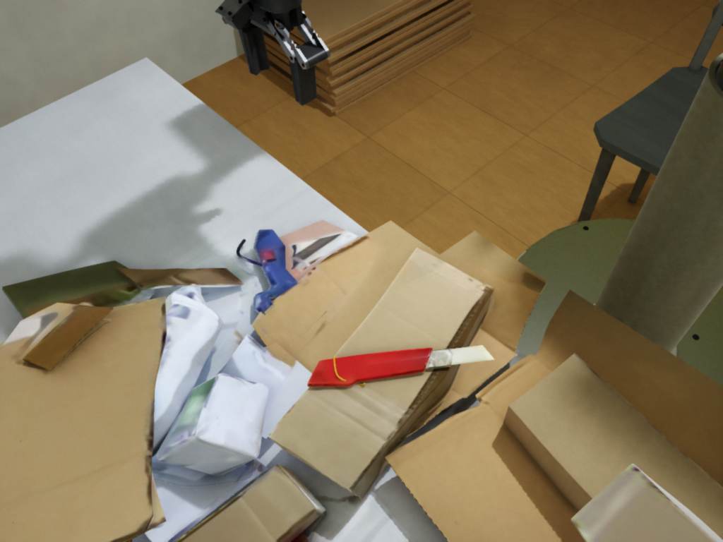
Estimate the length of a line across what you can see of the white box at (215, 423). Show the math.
Physical size: about 9.7 cm
Opposite edges: (203, 472), (228, 374)
Size in pixels = sqrt((228 - 203)^2 + (472 - 374)^2) = 101 px
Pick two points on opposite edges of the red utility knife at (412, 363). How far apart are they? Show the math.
Physical size: about 18.6 cm
Opposite edges: (312, 374), (492, 356)
Size in pixels = sqrt((492 - 312)^2 + (374 - 356)^2) = 181 px
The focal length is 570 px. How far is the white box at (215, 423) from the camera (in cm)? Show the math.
Depth = focal length * physical size / size in pixels = 570 * 9.7 / 101 = 54.7 cm
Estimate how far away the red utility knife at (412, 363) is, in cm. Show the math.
Depth = focal length * physical size / size in pixels = 570 * 18.6 / 181 = 58.6 cm
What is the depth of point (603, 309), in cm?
103.9
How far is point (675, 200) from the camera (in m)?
0.778
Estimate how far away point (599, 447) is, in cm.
51.9
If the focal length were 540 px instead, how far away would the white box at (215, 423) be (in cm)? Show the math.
Depth = focal length * physical size / size in pixels = 540 * 9.7 / 101 = 51.9 cm
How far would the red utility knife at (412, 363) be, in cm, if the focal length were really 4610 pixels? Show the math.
Depth = focal length * physical size / size in pixels = 4610 * 18.6 / 181 = 473.7 cm
